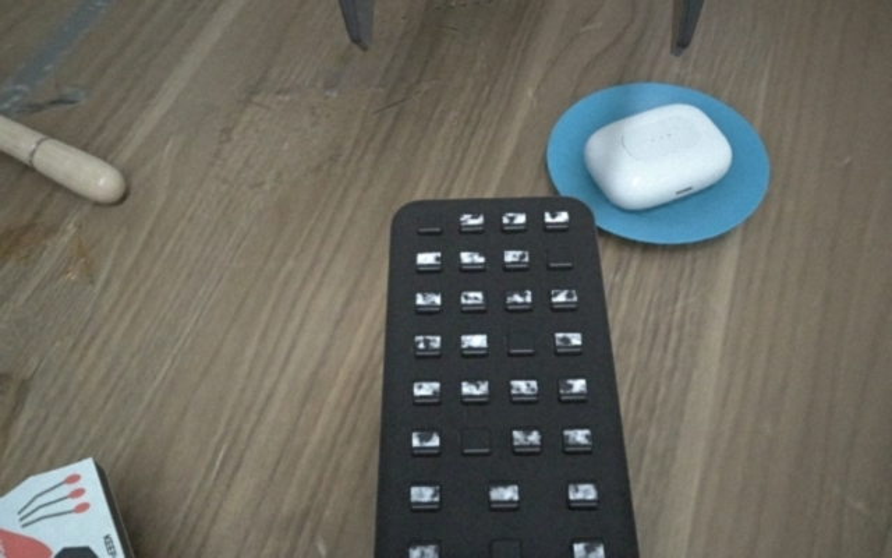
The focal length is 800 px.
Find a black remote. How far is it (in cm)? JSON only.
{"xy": [478, 276], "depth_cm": 18.9}
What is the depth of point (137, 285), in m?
0.344
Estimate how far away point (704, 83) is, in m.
0.399
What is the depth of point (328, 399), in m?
0.308
